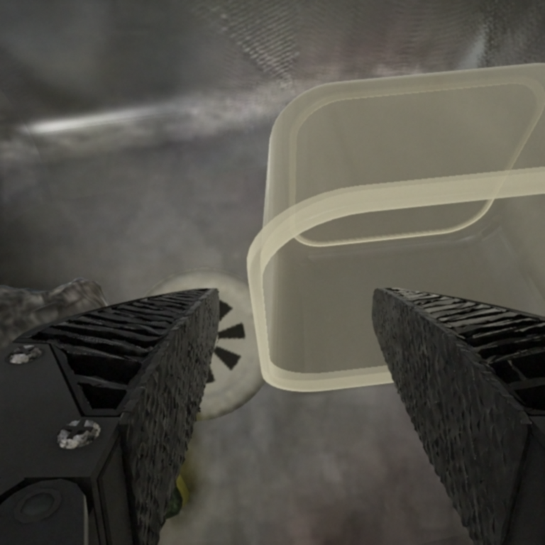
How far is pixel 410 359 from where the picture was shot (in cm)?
9.4

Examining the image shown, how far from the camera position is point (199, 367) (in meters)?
0.096

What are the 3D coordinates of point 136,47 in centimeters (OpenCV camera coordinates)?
(-7.3, -12.0, 23.9)

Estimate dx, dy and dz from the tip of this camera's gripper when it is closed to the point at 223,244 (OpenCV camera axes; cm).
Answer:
(-3.4, -2.4, 12.5)

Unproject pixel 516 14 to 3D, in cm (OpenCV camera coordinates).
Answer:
(12.5, -13.3, 23.0)

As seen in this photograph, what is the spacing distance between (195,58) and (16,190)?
5.12 inches

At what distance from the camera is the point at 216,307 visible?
119 millimetres

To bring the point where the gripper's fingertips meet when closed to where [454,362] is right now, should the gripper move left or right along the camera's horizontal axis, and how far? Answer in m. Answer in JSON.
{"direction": "right", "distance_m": 0.023}

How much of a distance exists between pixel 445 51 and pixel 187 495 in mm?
275

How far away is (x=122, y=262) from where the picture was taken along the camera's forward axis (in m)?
0.247

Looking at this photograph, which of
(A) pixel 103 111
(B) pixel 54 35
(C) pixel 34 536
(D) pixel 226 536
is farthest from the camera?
(A) pixel 103 111

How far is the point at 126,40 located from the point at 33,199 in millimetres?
105

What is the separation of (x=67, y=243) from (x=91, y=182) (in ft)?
0.132

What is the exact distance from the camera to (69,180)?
26.7 cm

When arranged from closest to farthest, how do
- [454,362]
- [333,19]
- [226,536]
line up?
[454,362], [226,536], [333,19]

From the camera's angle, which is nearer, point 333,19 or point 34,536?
point 34,536

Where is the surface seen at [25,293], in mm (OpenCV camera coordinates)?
(-114, 10, 206)

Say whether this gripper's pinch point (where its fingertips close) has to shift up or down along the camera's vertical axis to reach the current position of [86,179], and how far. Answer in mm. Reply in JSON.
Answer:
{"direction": "up", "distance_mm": 64}

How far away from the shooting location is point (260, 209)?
25.8 cm

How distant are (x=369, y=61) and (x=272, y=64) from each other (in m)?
0.061

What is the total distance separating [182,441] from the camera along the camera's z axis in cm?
8.3

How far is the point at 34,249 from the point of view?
0.250 meters

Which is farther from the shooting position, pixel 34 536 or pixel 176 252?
pixel 176 252

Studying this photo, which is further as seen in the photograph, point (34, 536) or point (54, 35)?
point (54, 35)

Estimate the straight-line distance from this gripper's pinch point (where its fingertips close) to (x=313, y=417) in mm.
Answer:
110

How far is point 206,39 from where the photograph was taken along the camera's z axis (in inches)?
9.56
